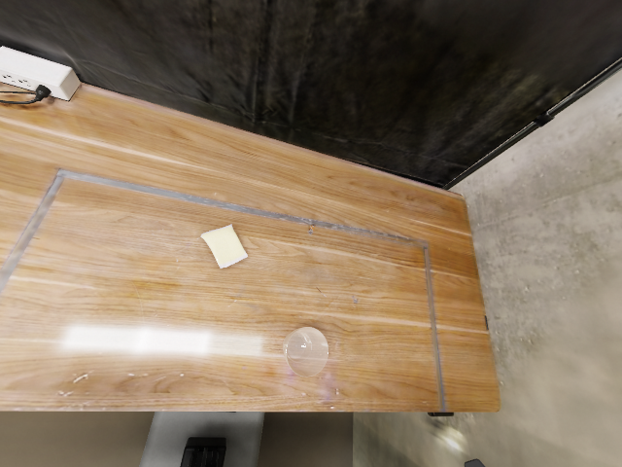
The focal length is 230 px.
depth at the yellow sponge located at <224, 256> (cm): 56.6
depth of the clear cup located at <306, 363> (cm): 52.2
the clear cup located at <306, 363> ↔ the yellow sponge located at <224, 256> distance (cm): 31.4
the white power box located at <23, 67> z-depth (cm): 52.5
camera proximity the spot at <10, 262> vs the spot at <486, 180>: spot at <10, 262>
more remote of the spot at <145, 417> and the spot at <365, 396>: spot at <145, 417>
